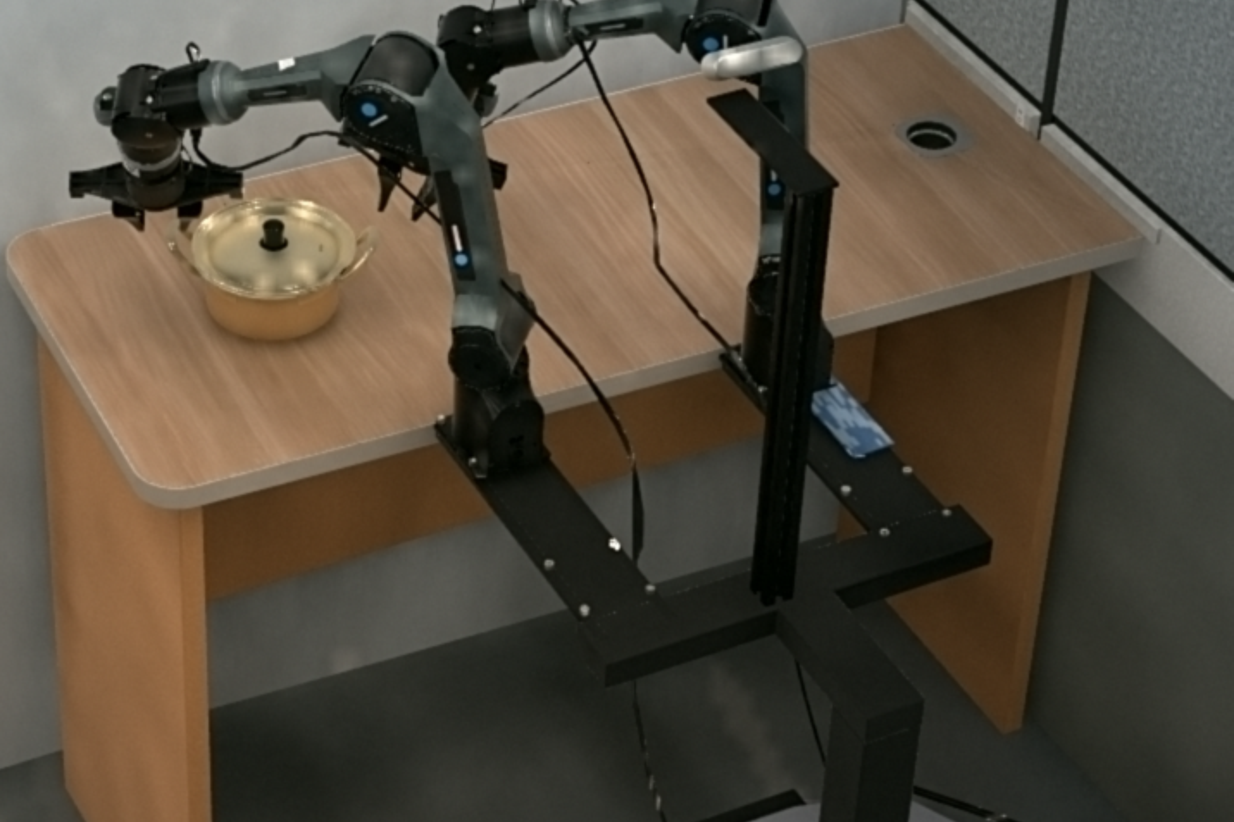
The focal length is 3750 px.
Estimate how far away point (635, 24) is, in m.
3.47
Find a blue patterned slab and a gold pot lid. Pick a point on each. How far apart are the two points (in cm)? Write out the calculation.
Blue patterned slab: pixel (848, 424), depth: about 362.8 cm
Gold pot lid: pixel (278, 228), depth: about 370.8 cm
Offset across the image: about 58.7 cm
Depth offset = 370.8 - 362.8 = 8.0 cm
Total distance = sqrt(offset across the image^2 + depth offset^2) = sqrt(58.7^2 + 8.0^2) = 59.2 cm
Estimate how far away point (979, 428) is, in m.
4.21
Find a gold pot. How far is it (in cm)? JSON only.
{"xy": [235, 312], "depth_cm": 371.0}
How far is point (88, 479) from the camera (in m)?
3.85
